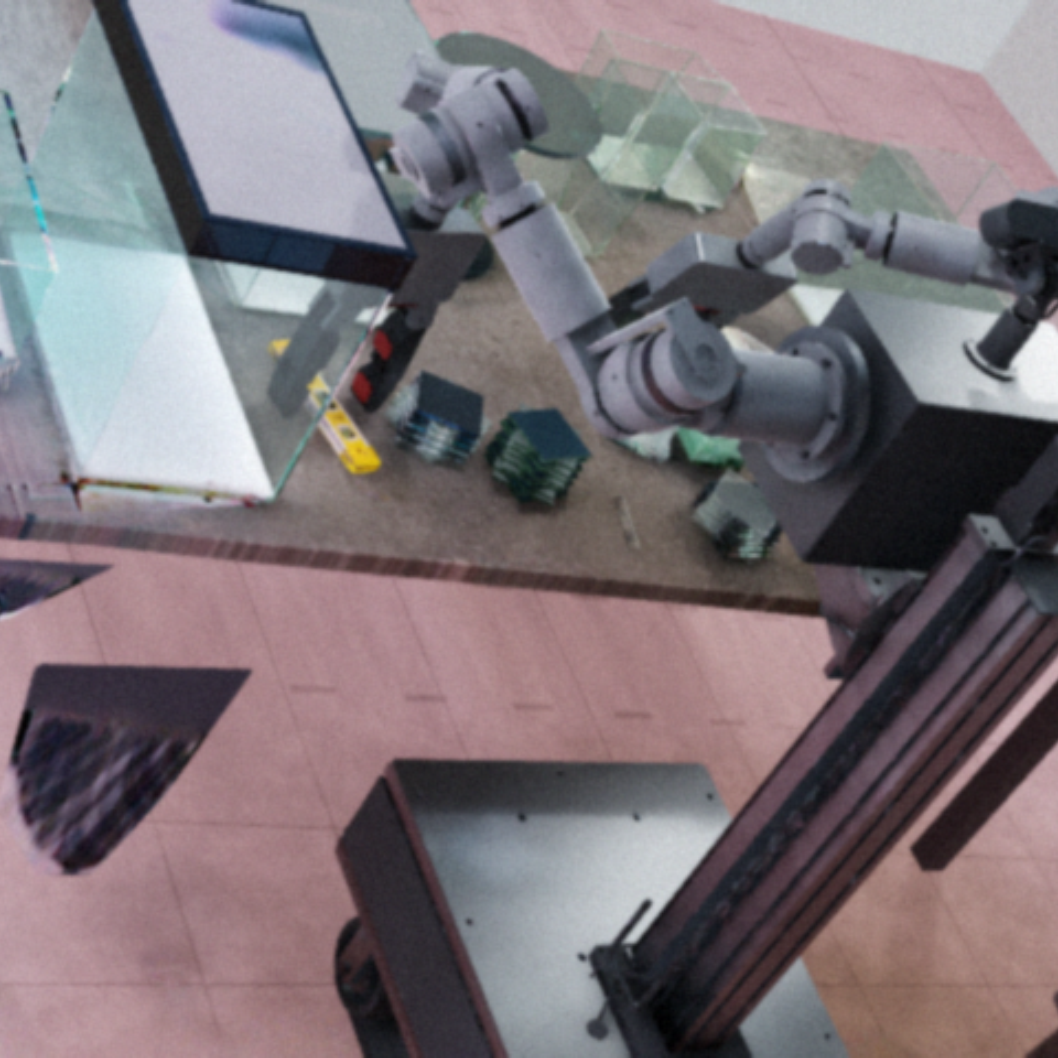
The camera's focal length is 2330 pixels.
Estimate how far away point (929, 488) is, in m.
2.508
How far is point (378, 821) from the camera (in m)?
2.999
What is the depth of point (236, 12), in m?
2.687
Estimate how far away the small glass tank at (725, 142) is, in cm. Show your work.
True size ≈ 18.2 cm
Edges: (688, 202), (747, 108)
Apparent size = √((747 - 688)² + (202 - 108)²) = 111 px
Depth = focal length · true size / apparent size = 2330 · 18.2 / 111 = 382.0 cm
